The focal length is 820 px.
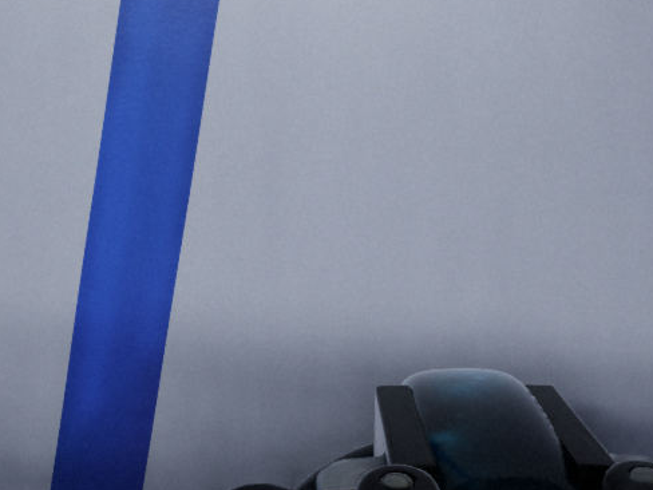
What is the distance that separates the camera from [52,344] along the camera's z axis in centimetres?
21.5

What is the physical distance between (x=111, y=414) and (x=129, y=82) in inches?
3.39

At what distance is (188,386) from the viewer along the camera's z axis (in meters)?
0.22

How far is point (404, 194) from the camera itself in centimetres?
21.2

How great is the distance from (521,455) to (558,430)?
0.044 ft

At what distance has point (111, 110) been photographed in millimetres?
207

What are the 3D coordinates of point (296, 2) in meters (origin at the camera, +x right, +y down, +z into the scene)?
(-0.008, -0.061, 0.205)

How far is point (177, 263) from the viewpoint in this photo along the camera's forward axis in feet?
0.70

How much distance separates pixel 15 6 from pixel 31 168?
4.0cm

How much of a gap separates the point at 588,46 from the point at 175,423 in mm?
145

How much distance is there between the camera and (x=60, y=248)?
0.694 feet

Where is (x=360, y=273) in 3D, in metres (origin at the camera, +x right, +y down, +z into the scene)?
(0.009, 0.007, 0.214)

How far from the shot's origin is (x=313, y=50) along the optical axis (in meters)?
0.21

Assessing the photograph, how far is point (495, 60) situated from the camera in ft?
0.68

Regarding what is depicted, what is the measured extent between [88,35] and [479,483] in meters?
0.14

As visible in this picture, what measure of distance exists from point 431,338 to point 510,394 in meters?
0.07

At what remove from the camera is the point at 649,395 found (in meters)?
0.22

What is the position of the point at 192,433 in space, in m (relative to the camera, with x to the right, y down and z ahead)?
(-0.036, 0.050, 0.219)
